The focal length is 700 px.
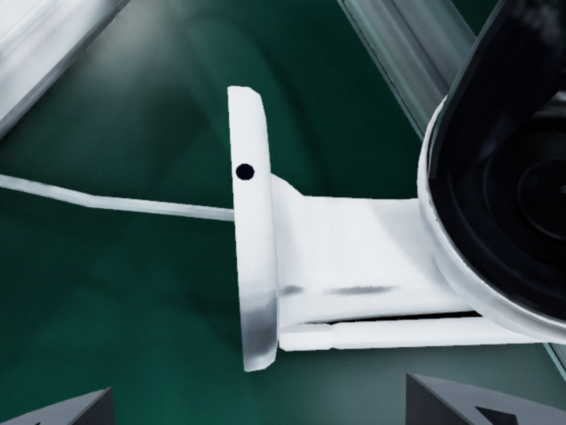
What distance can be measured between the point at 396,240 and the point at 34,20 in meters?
0.140

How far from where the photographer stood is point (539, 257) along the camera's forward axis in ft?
0.639

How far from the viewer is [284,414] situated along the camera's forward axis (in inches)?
9.08

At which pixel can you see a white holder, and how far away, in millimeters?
(391, 271), 214 millimeters

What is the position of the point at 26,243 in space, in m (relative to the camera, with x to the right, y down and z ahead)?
(-0.093, 0.011, 0.255)

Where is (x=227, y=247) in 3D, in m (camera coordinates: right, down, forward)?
(-0.020, 0.013, 0.257)

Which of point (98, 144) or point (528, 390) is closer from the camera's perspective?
point (528, 390)

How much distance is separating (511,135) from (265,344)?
0.098 metres

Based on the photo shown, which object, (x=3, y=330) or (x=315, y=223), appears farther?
(x=3, y=330)

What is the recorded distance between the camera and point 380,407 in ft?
0.763

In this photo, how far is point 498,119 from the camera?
0.197 m

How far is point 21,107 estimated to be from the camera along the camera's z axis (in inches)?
10.57

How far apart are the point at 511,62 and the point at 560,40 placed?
29mm

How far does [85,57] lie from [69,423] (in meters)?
0.223

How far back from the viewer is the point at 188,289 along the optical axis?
249 millimetres

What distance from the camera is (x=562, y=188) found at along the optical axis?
0.666 feet

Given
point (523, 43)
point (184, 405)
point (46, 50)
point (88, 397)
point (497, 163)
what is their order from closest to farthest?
1. point (88, 397)
2. point (523, 43)
3. point (497, 163)
4. point (184, 405)
5. point (46, 50)

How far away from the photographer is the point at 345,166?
0.274 m
